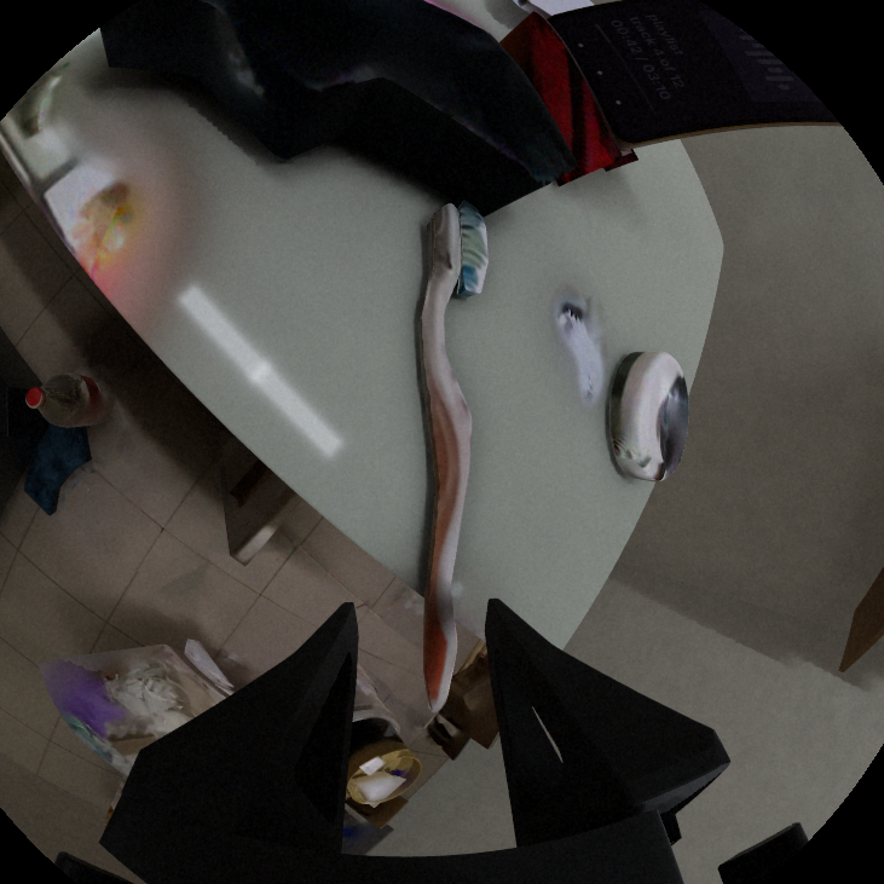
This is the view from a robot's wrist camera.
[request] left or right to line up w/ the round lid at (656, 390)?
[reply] Compared with the jaws, the round lid at (656, 390) is off to the right.
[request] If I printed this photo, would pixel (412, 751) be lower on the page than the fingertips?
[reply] Yes.
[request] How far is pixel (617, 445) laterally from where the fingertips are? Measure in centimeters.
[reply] The left/right displacement of pixel (617, 445) relative to the tool tip is 10.0 cm to the right.
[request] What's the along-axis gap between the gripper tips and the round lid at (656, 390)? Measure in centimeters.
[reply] Along the gripper's pointing direction, the round lid at (656, 390) lies ahead of the fingertips by 7.2 cm.
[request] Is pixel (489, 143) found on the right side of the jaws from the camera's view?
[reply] yes
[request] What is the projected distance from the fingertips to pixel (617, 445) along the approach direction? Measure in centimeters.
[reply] The along-axis distance from the fingertips to pixel (617, 445) works out to 7.8 cm.
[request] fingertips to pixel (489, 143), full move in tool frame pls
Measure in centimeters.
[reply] Using the gripper's own axes, the move from the fingertips to pixel (489, 143) is 1.9 cm to the right, 13.6 cm up and 2.1 cm forward.
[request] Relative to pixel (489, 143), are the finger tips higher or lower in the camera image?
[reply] The finger tips are lower in the camera image.
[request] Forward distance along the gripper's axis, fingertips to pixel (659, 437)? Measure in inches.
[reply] The gripper's remaining advance to be level with pixel (659, 437) is 2.8 in.
